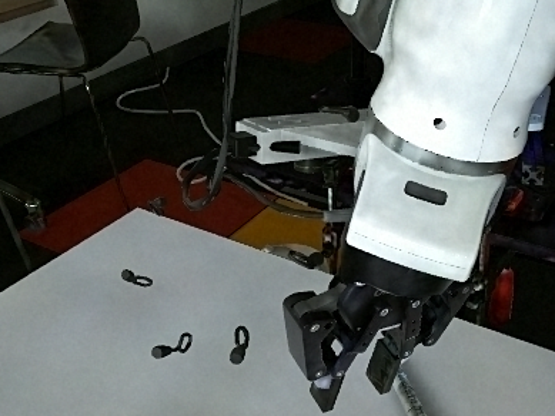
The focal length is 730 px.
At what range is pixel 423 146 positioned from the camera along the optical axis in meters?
0.362

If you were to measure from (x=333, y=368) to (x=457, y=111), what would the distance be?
0.666 ft

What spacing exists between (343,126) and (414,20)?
0.121m

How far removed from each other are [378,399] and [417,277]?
0.315 m

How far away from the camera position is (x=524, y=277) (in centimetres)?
203.1

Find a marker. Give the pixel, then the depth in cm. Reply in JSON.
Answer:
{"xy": [403, 388], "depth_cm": 68.1}

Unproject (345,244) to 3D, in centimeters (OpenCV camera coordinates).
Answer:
(4.2, 2.2, 43.8)

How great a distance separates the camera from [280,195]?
98.44 inches

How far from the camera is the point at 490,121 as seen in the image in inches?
13.91

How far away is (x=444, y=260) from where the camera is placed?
342 mm

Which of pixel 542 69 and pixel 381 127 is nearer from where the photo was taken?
pixel 542 69

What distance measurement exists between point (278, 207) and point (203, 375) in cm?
38.1

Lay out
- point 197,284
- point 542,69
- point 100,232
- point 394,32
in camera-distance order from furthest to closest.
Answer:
point 100,232 → point 197,284 → point 394,32 → point 542,69

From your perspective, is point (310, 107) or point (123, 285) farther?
point (310, 107)

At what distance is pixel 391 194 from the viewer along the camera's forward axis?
1.172 feet

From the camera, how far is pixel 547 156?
0.959 meters

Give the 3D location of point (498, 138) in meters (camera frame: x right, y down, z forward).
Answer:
(0.112, -0.035, 0.360)

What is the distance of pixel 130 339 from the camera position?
31.22 inches
